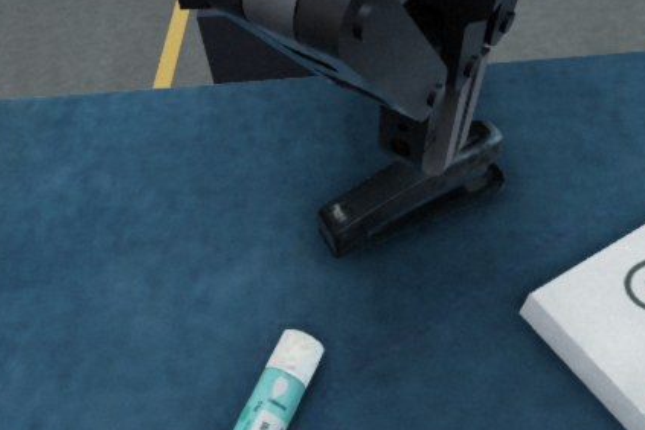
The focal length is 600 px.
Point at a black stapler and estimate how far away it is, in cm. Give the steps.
Pixel: (421, 195)
Edge pixels: (323, 241), (501, 148)
Apparent span = √((501 − 323)² + (241 − 148)²) = 201 px
Actual span ≈ 11.3 cm
Depth = focal length × actual span / apparent span = 600 × 11.3 / 201 = 33.7 cm
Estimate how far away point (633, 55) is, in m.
0.418
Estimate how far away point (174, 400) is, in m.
0.329
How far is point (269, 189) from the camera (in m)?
0.395
